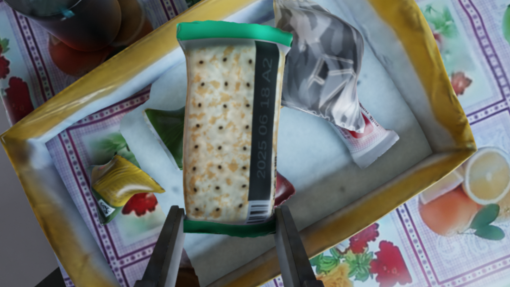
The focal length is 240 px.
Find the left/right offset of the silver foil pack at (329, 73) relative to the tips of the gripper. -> 7.0 centimeters right or so.
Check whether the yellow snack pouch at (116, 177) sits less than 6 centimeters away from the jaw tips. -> nope
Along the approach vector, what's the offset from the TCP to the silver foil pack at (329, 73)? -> About 7.2 centimeters along the axis.
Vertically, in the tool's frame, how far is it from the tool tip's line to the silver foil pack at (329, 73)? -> The silver foil pack at (329, 73) is 6.8 centimeters up.
